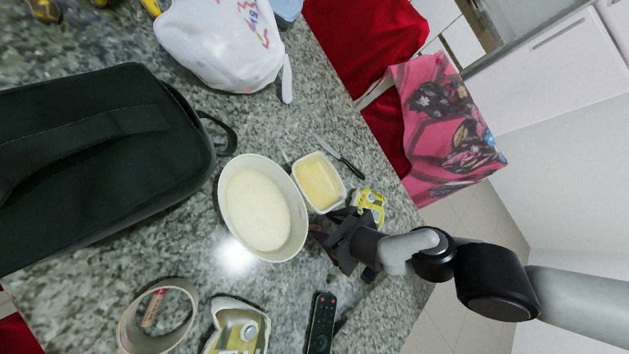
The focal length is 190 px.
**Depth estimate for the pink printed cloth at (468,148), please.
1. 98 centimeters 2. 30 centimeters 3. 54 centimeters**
3

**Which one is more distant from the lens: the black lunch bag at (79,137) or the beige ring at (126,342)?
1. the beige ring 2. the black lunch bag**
1

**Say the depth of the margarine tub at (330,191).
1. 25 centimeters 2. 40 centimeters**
2

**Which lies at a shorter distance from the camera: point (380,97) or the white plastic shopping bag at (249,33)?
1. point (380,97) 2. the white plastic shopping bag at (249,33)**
2

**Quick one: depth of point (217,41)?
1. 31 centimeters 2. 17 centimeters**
1

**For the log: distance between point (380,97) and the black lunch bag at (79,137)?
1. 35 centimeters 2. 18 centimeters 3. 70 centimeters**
3

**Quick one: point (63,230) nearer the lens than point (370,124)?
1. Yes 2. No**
1

